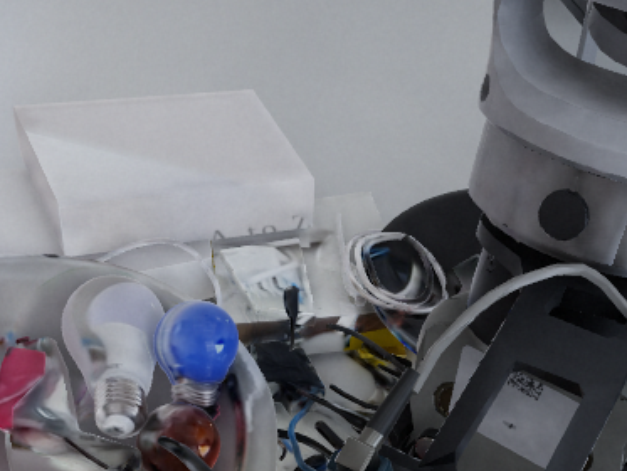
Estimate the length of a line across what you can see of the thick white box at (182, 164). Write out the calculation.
Physical size ≈ 18.3 cm
Opposite edges: (33, 182), (295, 151)
Size in the image = √((295 - 33)² + (182 - 151)²) = 264 px
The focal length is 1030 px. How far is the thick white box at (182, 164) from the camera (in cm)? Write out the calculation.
Distance = focal length × physical size / size in the image = 1030 × 18.3 / 264 = 71.4 cm
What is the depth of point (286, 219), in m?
0.721
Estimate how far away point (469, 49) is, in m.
1.089
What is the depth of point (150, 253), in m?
0.693
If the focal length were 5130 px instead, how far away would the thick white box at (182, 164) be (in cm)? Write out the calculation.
Distance = focal length × physical size / size in the image = 5130 × 18.3 / 264 = 355.6 cm
